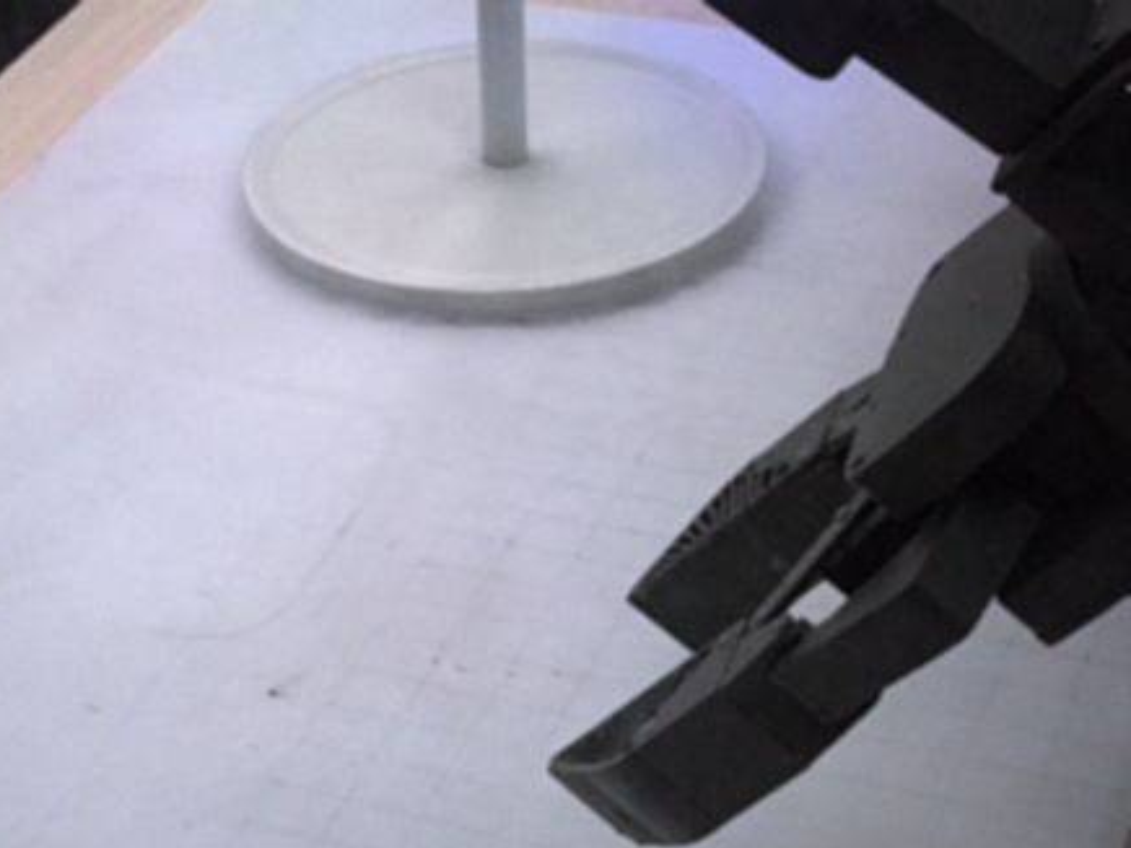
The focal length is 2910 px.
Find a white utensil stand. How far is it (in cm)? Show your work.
Position in the image: (455, 208)
Endpoints: (243, 159), (770, 159)
Size in the image = 770 − 243 = 527 px
True size ≈ 21.0 cm
Distance = focal length × true size ÷ size in the image = 2910 × 21.0 ÷ 527 = 116.0 cm
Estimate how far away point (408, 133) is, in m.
1.188
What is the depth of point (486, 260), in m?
1.101
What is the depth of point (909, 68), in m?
0.518
